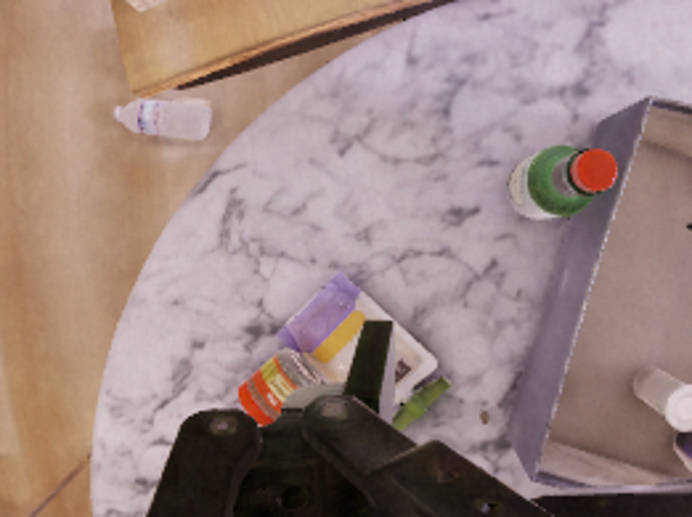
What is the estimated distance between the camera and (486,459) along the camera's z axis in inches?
20.62

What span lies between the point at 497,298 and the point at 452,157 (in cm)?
11.8

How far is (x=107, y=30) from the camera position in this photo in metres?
1.305

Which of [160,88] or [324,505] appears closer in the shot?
[324,505]

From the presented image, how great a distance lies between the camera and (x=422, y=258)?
1.710ft

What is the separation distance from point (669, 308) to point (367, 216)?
0.862 feet

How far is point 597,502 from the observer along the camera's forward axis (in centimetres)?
8.8

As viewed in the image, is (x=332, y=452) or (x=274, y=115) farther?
(x=274, y=115)

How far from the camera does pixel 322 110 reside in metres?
0.524

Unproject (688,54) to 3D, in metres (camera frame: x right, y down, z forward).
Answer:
(0.286, -0.180, 0.492)

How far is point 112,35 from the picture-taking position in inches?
51.36

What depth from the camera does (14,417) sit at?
1.367 m

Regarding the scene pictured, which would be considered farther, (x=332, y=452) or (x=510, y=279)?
(x=510, y=279)

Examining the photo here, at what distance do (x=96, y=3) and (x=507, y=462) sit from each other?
1.268 metres

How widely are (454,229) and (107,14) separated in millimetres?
1114

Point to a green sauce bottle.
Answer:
(552,192)

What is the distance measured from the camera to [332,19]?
47.4 centimetres

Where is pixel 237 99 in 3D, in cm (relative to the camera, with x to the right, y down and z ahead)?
(-22.1, -31.6, 128.4)
